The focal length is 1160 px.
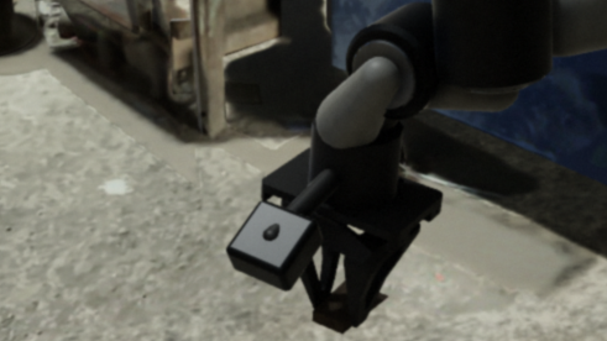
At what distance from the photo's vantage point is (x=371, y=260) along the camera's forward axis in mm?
719

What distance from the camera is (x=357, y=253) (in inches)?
28.46

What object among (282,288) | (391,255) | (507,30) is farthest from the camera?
(391,255)

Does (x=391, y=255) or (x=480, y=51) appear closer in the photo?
(x=480, y=51)

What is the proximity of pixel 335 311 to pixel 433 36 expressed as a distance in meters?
0.218

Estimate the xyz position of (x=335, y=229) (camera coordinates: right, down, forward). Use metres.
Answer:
(0.020, 0.037, 0.729)

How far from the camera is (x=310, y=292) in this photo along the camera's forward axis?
783mm

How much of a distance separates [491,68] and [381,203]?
13.7cm

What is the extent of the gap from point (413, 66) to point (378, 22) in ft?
0.109

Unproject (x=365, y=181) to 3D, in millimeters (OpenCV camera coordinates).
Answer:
(38, 6, 713)

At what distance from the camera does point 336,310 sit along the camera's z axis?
78.9 centimetres

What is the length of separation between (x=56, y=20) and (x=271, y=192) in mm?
880

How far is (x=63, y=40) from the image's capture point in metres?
1.536

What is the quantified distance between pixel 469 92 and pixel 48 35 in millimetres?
991

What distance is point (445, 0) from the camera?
24.54 inches

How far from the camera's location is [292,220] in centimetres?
67.7

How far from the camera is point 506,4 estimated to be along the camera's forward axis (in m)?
0.610

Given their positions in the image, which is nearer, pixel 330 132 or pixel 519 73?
pixel 519 73

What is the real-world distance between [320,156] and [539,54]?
155 millimetres

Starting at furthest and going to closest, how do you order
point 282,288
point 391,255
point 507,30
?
point 391,255 → point 282,288 → point 507,30

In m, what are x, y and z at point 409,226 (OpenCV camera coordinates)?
(0.065, 0.035, 0.714)

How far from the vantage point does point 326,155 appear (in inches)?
28.03

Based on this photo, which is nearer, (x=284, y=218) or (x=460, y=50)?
(x=460, y=50)
